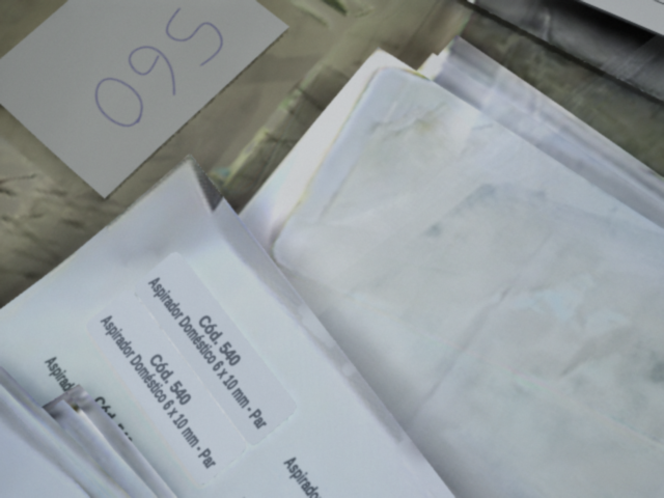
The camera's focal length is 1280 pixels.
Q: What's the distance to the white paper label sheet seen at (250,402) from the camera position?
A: I'd say 26.0 centimeters.
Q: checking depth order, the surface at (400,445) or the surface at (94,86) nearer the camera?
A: The surface at (400,445) is closer.
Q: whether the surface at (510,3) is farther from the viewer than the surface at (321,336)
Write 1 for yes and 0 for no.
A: 1
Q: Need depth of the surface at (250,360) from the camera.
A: Estimated at 26.2 centimeters.
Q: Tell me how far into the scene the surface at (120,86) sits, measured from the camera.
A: Its depth is about 30.8 centimeters.
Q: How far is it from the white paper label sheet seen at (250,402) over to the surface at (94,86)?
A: Straight line: 9.5 centimeters.
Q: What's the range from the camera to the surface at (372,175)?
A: It's about 28.9 centimeters away.
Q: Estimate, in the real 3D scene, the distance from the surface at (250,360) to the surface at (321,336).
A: Looks like 1.5 centimeters.
